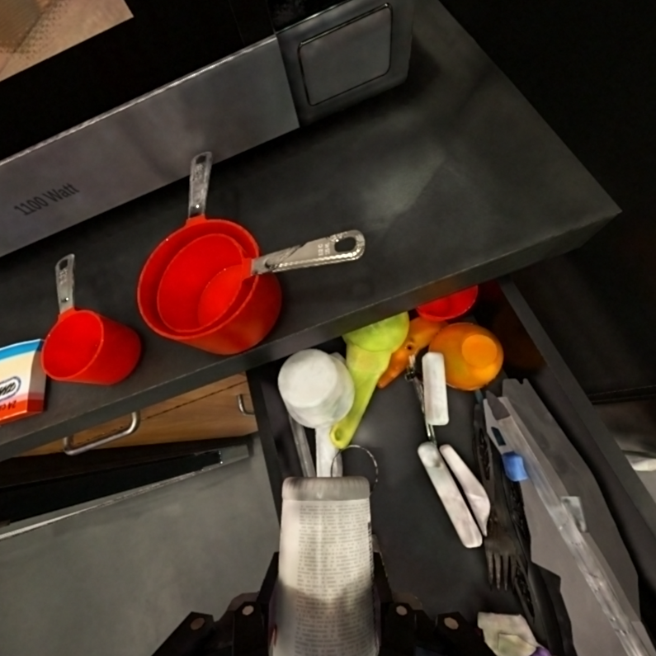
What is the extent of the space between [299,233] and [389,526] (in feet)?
0.98

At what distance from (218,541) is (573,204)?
1.28 metres

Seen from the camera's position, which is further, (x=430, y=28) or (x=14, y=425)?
(x=430, y=28)

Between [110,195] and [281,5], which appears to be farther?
[110,195]

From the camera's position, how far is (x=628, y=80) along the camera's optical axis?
16.6cm

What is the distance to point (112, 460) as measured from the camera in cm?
47.4

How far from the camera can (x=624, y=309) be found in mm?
196

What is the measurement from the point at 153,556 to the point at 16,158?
1.31 metres

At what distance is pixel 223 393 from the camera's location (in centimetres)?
37.8

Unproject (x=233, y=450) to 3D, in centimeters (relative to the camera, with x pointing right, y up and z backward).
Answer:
(-32.9, -44.1, -86.0)

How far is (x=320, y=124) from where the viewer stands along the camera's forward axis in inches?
10.79

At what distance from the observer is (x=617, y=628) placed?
0.532 ft

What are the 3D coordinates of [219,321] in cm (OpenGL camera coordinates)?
(-6.7, 0.2, -16.1)

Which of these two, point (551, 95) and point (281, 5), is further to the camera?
point (551, 95)

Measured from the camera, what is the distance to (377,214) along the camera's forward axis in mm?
222

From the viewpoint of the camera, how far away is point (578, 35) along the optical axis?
0.19m

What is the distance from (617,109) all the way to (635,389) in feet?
0.67

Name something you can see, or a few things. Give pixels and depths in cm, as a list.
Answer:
- small red measuring cup (110, 351): 19.0 cm
- clear plastic packaging (591, 573): 17.4 cm
